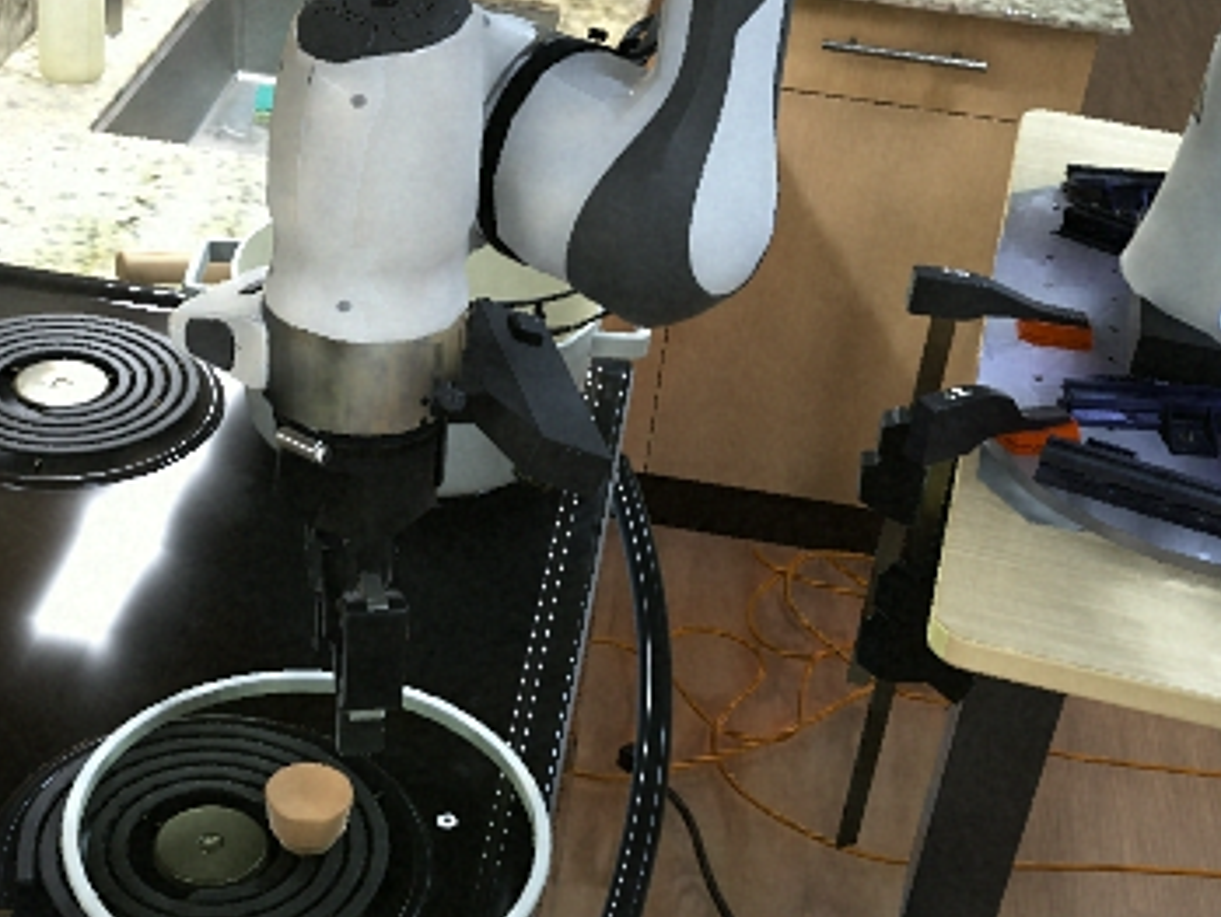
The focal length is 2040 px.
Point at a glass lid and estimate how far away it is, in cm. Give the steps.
Pixel: (239, 792)
Opposite edges: (63, 841), (548, 841)
Span in the image = 548 − 63 = 485 px
Real span ≈ 24.3 cm
Depth = focal length × real span / span in the image = 2040 × 24.3 / 485 = 102.2 cm
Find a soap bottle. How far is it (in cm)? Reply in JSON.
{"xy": [75, 43], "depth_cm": 196.7}
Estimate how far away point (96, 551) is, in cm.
125.4
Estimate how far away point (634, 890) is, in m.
1.14
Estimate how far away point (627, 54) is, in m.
0.88
